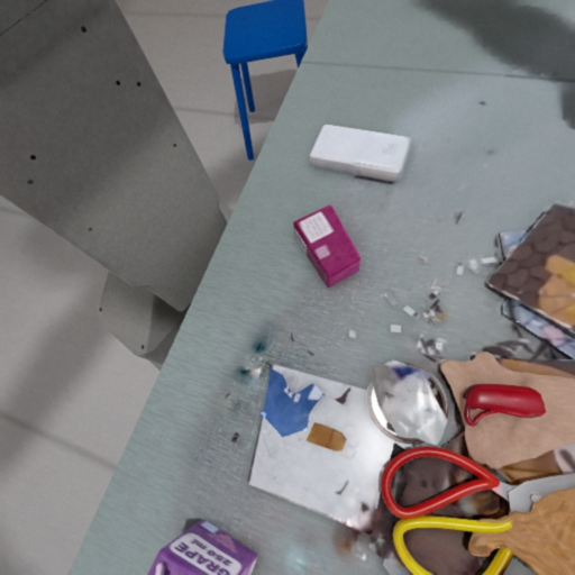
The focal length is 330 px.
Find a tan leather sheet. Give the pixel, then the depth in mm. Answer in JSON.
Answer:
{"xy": [521, 440], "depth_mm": 319}

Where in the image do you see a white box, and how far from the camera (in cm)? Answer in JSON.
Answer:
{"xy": [366, 162], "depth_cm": 48.5}

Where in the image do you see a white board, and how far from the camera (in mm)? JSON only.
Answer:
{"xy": [275, 456], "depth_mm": 368}

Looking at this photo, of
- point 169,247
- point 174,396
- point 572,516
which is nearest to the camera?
point 572,516

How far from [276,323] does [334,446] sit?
0.16 meters

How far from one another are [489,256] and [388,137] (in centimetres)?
22.5

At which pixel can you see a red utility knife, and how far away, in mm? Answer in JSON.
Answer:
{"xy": [475, 393], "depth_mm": 337}

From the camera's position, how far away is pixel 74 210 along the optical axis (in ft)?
1.10

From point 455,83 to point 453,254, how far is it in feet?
1.06

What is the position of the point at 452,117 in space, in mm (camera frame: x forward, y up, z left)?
(523, 267, -259)

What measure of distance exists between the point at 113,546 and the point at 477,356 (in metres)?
0.45

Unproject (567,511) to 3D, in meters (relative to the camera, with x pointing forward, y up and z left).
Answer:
(0.292, -0.196, -0.246)

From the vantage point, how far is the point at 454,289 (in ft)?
1.36

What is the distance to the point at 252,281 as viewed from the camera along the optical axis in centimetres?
46.3

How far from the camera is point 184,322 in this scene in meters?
0.45

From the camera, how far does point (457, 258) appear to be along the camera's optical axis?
430 mm

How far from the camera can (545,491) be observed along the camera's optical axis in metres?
0.30

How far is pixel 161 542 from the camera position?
35.6 cm

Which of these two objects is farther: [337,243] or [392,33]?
[392,33]

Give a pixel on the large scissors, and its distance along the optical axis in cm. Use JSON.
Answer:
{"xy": [412, 516], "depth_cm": 31.5}

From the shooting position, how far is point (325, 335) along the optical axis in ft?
1.37

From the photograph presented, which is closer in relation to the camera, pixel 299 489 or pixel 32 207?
pixel 32 207

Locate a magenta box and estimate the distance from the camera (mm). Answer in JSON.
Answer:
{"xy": [327, 229], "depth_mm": 435}
